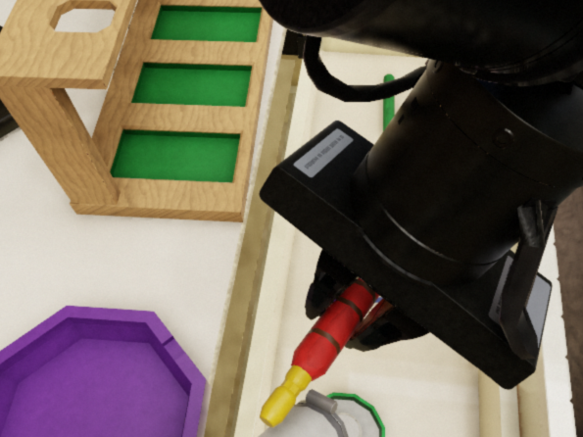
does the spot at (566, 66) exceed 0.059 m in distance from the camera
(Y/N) Y
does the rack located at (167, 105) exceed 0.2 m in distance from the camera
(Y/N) Y
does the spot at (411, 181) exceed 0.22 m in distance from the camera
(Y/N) N
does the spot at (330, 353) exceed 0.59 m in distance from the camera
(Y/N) N
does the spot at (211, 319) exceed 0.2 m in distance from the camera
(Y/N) Y
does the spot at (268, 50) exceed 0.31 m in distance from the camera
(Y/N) Y
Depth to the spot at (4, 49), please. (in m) Somewhere near 0.320 m.
